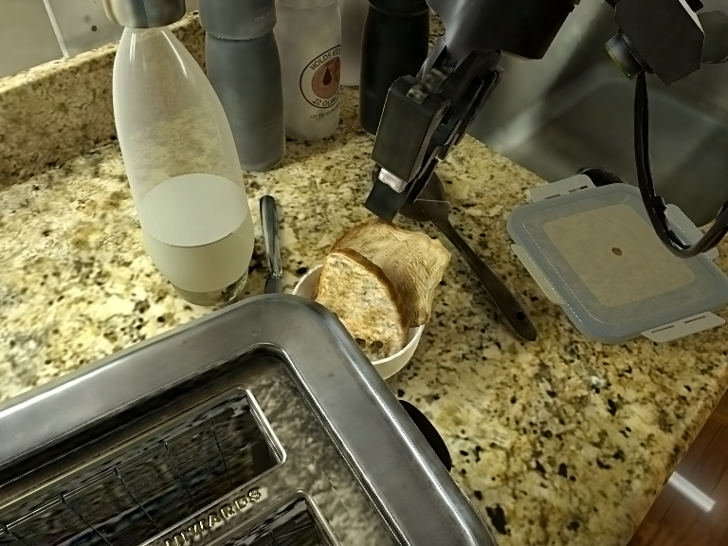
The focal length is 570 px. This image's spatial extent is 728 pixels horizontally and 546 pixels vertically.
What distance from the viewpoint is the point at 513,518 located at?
411mm

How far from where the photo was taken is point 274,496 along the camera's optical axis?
0.228 m

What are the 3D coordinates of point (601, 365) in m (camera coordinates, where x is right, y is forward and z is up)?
(0.206, 0.498, -0.080)

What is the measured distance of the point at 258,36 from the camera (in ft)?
1.694

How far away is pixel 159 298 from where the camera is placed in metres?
0.517

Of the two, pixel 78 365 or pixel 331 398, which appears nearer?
pixel 331 398

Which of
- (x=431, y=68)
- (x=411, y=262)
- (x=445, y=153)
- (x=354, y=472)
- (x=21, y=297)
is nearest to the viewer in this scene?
(x=354, y=472)

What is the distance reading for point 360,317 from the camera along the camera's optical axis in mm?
445

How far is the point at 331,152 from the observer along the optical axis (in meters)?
0.664

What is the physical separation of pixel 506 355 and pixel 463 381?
49 mm

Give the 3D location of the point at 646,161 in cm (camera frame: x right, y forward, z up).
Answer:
(19.4, 39.5, 7.6)

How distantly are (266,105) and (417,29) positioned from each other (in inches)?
6.78

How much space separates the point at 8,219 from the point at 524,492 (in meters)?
0.537

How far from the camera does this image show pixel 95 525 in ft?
0.919

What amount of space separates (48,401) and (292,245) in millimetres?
346

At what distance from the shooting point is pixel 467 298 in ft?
1.762

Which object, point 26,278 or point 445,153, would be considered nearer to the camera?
point 445,153
